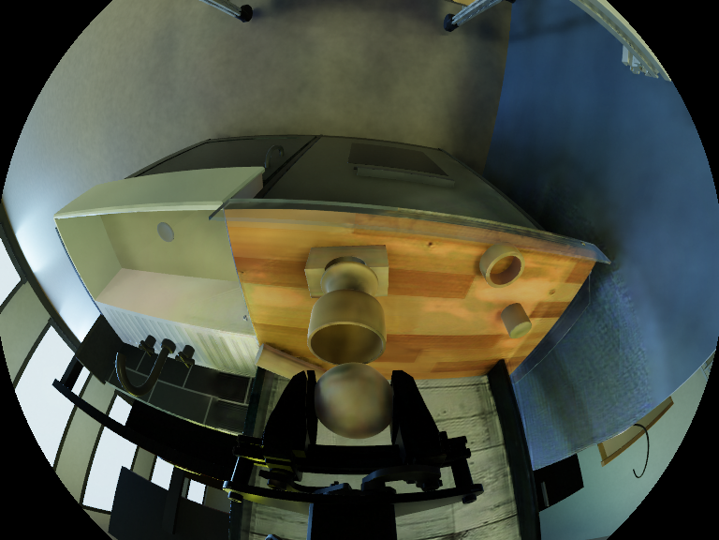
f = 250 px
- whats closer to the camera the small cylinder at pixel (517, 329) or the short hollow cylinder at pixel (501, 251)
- The short hollow cylinder.
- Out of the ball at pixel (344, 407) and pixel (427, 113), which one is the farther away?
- Pixel (427, 113).
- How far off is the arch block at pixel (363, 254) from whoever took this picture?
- Around 7.4 inches.
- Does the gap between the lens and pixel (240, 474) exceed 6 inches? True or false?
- False.
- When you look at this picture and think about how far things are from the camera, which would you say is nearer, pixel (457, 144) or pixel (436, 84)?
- Pixel (436, 84).
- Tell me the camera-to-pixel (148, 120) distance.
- Around 20.4 inches.
